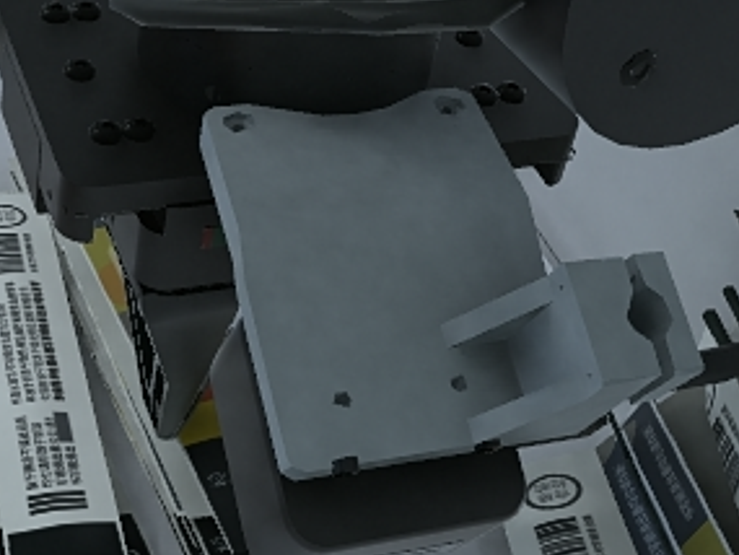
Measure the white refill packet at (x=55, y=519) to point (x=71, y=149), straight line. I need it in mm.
approx. 114 millimetres

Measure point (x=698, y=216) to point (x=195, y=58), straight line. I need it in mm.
approx. 180 millimetres

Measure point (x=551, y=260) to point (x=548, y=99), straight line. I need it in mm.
approx. 197 millimetres

